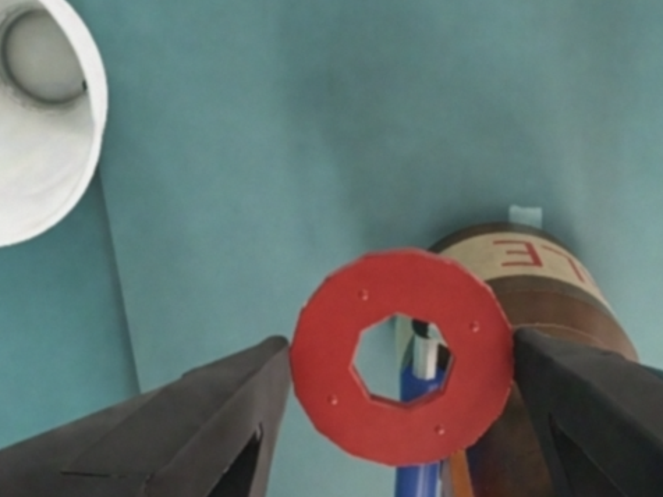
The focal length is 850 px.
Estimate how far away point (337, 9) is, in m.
0.28
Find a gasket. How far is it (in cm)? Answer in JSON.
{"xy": [484, 358], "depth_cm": 16.2}
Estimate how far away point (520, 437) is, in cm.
21.4
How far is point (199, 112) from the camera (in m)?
0.29
